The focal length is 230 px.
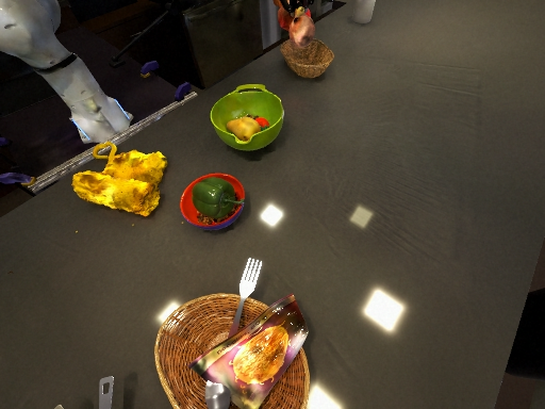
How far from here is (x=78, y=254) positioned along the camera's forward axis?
1.629 ft

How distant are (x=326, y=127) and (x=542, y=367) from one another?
3.941 ft

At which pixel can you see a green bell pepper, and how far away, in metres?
(209, 201), 0.446 metres

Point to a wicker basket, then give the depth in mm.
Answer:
[301, 59], 886 mm

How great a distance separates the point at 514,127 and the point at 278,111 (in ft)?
2.098

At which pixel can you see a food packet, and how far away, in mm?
(258,372), 301 mm

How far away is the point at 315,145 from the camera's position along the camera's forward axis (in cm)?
63.6

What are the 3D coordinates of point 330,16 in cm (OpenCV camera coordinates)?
(27.3, -88.4, 110.1)

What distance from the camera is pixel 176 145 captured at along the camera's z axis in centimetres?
66.7

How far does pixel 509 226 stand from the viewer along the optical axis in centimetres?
47.7

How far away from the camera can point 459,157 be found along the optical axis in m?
0.585

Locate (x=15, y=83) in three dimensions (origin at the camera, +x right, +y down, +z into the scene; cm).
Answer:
(-114.6, -53.9, 104.3)

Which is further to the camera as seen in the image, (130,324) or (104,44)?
(104,44)

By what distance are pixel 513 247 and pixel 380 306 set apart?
0.972 ft

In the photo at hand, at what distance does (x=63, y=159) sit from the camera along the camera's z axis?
0.773 meters

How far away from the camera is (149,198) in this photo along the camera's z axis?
51.6 cm

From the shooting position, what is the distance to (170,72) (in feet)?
7.213

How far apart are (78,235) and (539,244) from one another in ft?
3.122

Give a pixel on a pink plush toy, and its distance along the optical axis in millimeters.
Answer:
[302, 29], 669 millimeters

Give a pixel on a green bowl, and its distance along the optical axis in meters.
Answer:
(261, 101), 0.658 meters

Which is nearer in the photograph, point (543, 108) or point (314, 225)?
point (314, 225)

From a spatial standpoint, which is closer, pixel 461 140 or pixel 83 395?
pixel 83 395
